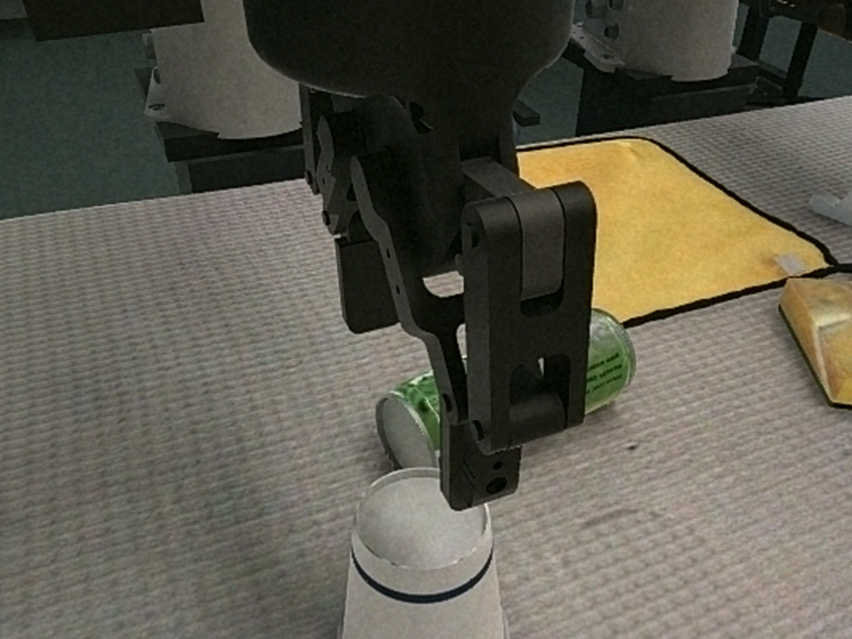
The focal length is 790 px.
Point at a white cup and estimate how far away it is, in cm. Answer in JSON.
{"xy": [411, 551], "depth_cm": 28.1}
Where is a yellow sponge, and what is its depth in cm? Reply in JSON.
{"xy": [848, 368], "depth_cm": 45.6}
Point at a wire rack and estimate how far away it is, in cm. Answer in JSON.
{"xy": [849, 213], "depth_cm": 64.8}
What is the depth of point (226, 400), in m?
0.46
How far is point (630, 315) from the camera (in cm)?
53.6
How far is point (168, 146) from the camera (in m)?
0.70
